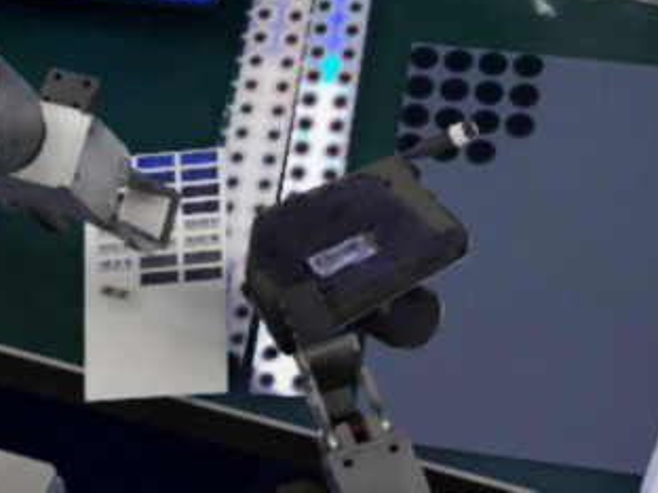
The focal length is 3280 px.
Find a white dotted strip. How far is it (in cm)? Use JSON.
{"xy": [313, 129], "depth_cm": 190.2}
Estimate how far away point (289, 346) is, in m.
1.69
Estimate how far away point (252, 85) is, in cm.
192.2
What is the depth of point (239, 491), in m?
2.18
